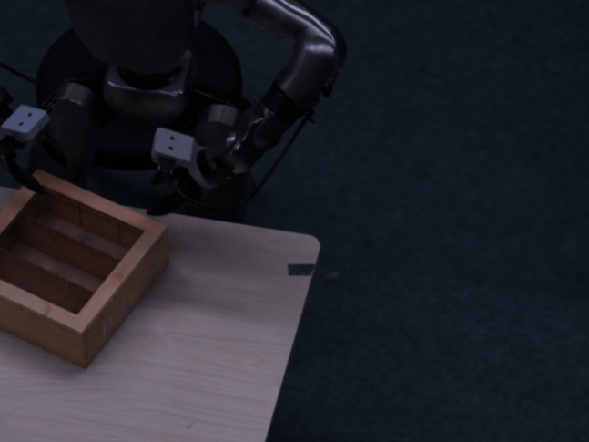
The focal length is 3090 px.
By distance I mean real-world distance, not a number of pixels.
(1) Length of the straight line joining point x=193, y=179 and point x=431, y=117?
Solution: 4.1 ft
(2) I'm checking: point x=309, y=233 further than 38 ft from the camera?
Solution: no
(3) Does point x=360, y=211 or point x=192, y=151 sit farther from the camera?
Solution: point x=360, y=211
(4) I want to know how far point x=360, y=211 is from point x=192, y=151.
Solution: 3.5 ft
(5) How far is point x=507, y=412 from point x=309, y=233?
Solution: 1.7 ft
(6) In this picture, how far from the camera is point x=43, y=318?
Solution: 14.5 ft
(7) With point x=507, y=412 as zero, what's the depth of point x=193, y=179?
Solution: -2.4 ft
